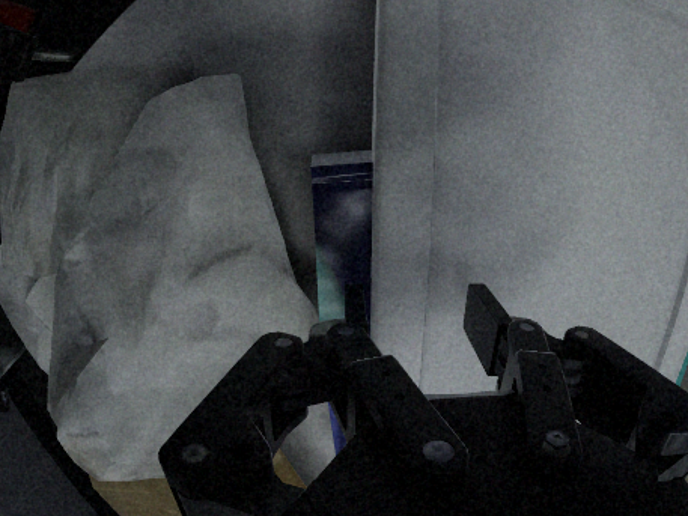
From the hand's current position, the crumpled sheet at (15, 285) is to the left.
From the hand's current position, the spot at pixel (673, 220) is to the right.
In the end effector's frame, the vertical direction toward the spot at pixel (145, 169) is up.
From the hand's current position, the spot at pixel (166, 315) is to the left.
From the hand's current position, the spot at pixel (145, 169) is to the left.
